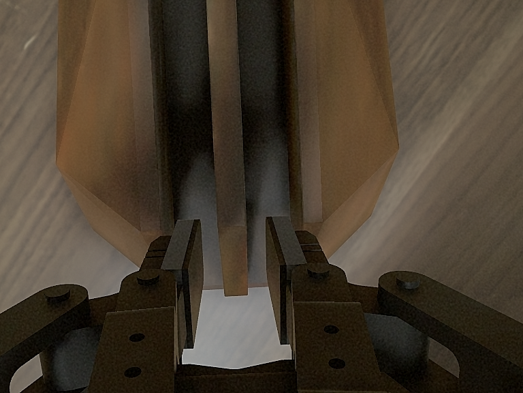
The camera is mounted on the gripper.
The distance between the camera and the spot at (509, 35) comes out to 0.218 metres.
As shown by the wrist cam, the gripper reaches the spot at (509, 35) in aim by moving up.
Moving straight along its axis, the tool tip reaches the level of the spot at (128, 242) after 0.041 metres.
Centering the tool tip on the spot at (128, 242) calls for a sideways translation of 0.040 metres left.
